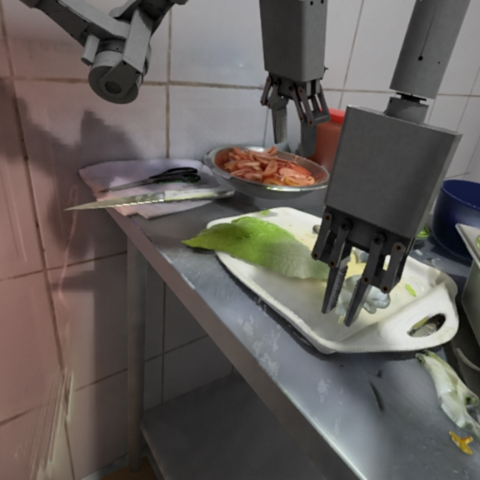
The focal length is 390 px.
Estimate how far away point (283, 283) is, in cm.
51.8
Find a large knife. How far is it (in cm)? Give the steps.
Pixel: (203, 195)
Opposite edges: (73, 206), (234, 190)
Span in the image = √((234 − 73)² + (206 − 190)²) = 162 px
Physical span ≈ 26.7 cm
Depth = focal length × physical span ÷ span in the image = 390 × 26.7 ÷ 162 = 64.3 cm
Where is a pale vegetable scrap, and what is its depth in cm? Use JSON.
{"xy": [444, 381], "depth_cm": 40.6}
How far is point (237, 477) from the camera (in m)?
0.95
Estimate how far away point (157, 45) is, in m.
0.70
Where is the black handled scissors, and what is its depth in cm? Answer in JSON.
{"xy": [175, 177], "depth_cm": 76.0}
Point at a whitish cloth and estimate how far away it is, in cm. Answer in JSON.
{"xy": [120, 173], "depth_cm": 74.3}
